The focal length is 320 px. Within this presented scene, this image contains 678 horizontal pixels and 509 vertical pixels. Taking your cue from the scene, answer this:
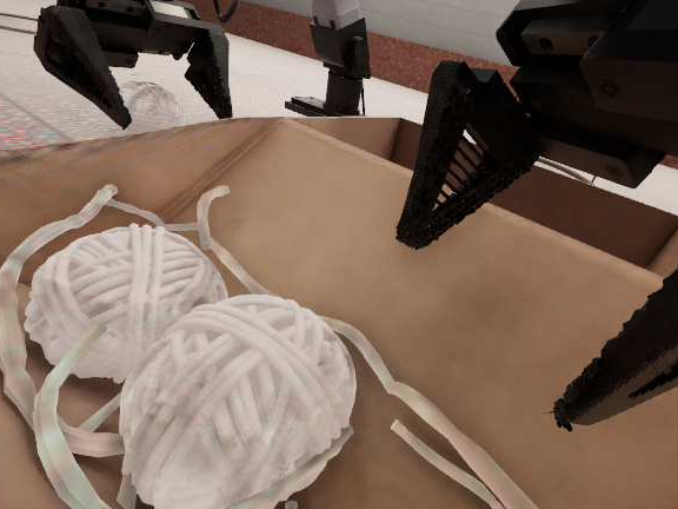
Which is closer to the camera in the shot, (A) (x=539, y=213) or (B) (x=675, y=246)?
(B) (x=675, y=246)

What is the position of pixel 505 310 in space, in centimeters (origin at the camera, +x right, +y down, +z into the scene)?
(8.6, 2.8, 15.5)

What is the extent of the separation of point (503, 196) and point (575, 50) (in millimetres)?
284

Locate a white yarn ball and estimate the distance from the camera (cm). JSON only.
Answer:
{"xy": [267, 396], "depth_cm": 9.7}

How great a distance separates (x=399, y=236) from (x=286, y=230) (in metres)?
0.089

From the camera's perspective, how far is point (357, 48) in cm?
51.3

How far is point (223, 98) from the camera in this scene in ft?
1.162

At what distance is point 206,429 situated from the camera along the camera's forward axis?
0.303 ft

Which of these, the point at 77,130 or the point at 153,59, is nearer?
the point at 77,130

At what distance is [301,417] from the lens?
4.12 inches

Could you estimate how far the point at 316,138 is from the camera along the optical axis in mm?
255

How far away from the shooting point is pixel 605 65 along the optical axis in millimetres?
73

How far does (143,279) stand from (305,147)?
0.506ft

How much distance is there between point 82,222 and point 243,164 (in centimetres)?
11.4

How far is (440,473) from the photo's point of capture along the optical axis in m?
0.128

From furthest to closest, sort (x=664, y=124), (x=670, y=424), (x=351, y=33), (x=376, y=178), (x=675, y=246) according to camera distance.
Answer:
(x=351, y=33), (x=675, y=246), (x=376, y=178), (x=670, y=424), (x=664, y=124)

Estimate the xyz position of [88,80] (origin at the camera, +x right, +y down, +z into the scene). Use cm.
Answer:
(-20.1, -14.3, 29.7)

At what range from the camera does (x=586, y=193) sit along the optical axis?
0.300 m
